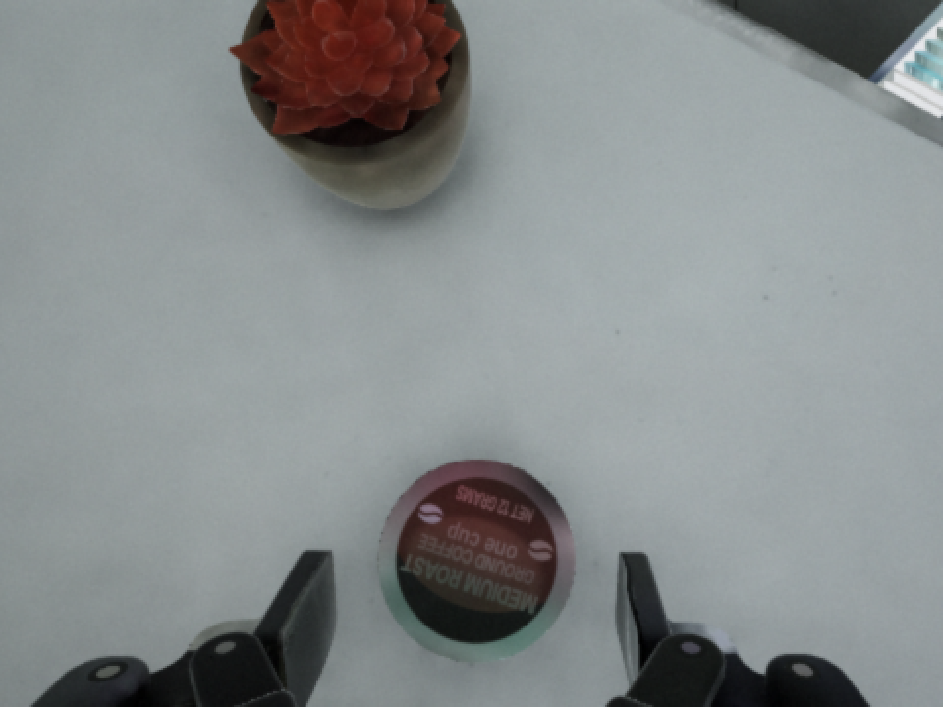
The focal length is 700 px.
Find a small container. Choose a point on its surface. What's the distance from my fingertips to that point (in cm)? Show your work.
Where the fingertips would meet: pixel (478, 572), depth ≈ 18.0 cm
Small container: pixel (358, 116), depth ≈ 17.9 cm
Ahead = object depth − fingertip depth = 17.9 − 18.0 = -0.1 cm
Right of the fingertips ≈ -3.1 cm
Down from the fingertips ≈ -11.7 cm
Distance = √(ahead² + right² + down²) = √((-0.1)² + (-3.1)² + (-11.7)²) = 12.1 cm
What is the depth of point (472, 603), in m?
0.17
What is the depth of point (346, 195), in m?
0.21
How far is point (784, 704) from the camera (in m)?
0.12
